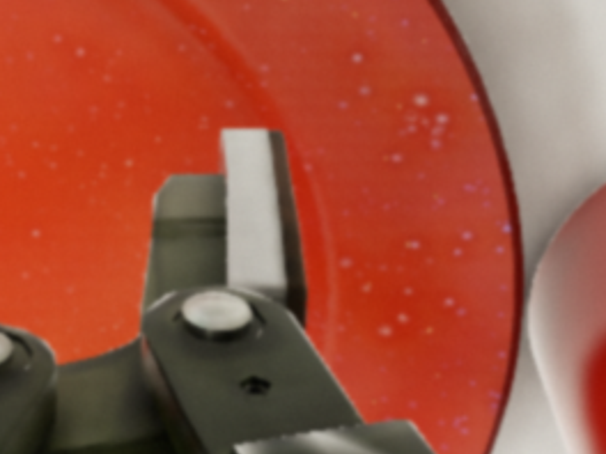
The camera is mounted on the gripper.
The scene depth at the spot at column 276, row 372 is 11.8 cm.
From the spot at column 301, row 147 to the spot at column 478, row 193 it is 3.5 cm.
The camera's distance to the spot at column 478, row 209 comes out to 31.2 cm.
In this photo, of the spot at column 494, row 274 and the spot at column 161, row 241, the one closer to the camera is the spot at column 161, row 241.
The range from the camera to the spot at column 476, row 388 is 33.1 cm.
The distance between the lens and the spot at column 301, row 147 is 31.2 cm.
